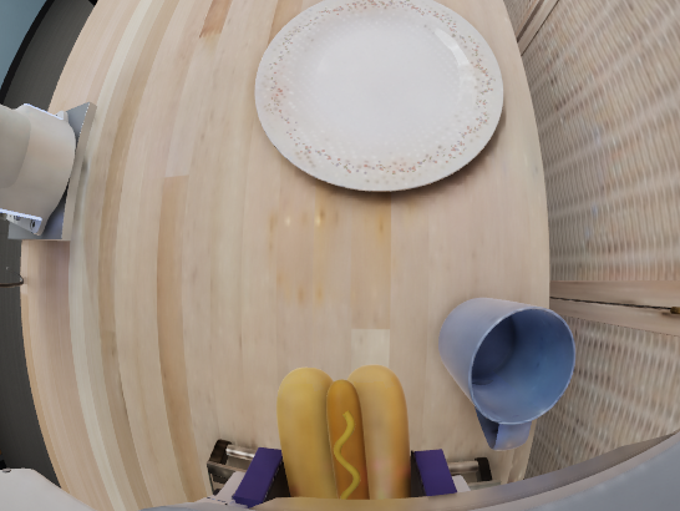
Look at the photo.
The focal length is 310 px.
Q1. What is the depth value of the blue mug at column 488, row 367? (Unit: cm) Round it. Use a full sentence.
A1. The blue mug at column 488, row 367 appears at a camera distance of 26 cm.

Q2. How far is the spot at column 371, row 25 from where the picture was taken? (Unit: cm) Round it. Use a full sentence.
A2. The spot at column 371, row 25 lies at roughly 29 cm from the camera.

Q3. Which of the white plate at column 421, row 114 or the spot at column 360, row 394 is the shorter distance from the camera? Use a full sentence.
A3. Looking at the white plate at column 421, row 114 and the spot at column 360, row 394, what sits nearer the lens is the spot at column 360, row 394.

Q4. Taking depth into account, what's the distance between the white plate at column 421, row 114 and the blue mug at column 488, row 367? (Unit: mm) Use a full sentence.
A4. distance from the white plate at column 421, row 114 to the blue mug at column 488, row 367 is roughly 255 mm

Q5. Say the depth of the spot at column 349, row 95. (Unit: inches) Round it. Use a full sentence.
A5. From the viewpoint of this photo, the spot at column 349, row 95 is 11 in away.

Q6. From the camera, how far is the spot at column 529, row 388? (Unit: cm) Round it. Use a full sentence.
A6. From the lens, the spot at column 529, row 388 is about 20 cm away.

